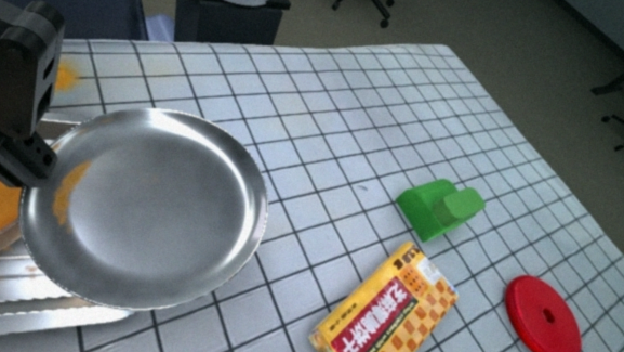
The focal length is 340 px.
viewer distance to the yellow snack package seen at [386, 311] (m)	0.306
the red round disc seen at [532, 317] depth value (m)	0.381
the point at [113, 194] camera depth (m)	0.208
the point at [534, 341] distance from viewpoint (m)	0.364
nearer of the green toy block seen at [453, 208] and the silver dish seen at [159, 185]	silver dish
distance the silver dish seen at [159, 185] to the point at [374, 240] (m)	0.241
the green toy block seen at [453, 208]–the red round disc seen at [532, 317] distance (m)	0.156
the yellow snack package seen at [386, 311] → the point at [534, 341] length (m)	0.189
